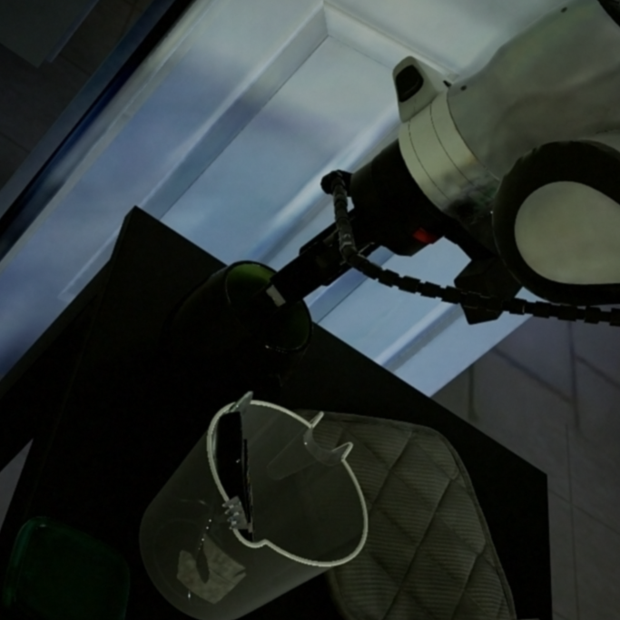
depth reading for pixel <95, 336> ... 1.09 metres
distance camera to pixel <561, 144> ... 0.82 metres
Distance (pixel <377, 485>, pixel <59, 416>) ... 0.29 metres
